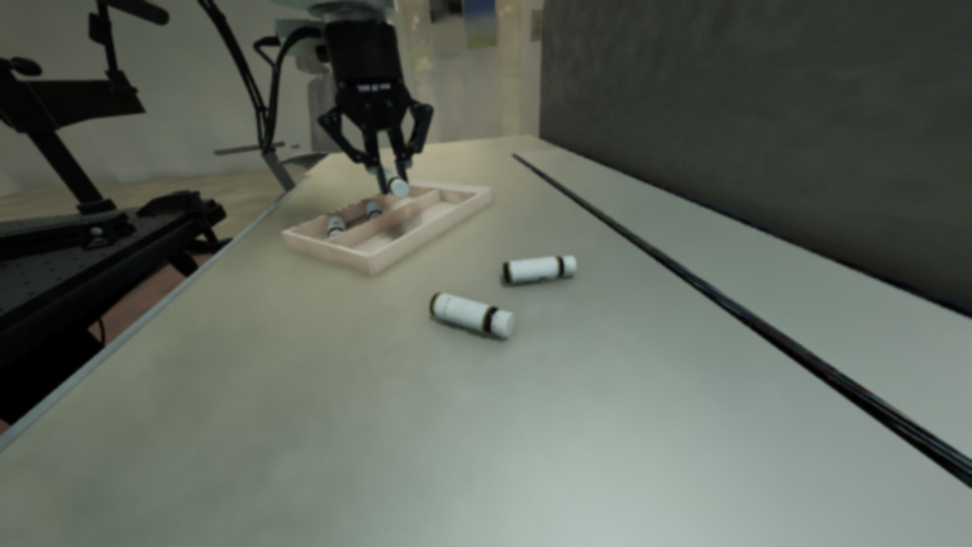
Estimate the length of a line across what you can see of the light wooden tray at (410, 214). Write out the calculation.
Real size ~ 29.8 cm
Edge pixels: (317, 256), (490, 189)
Apparent size = sqrt((490 - 317)**2 + (256 - 189)**2) = 186 px
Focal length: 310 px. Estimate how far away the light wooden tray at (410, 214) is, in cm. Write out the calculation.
Distance = focal length * real size / apparent size = 310 * 29.8 / 186 = 49.7 cm
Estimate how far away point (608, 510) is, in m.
0.160
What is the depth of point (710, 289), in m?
0.319
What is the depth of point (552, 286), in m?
0.334
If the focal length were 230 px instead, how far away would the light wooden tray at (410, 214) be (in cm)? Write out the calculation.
Distance = focal length * real size / apparent size = 230 * 29.8 / 186 = 36.8 cm
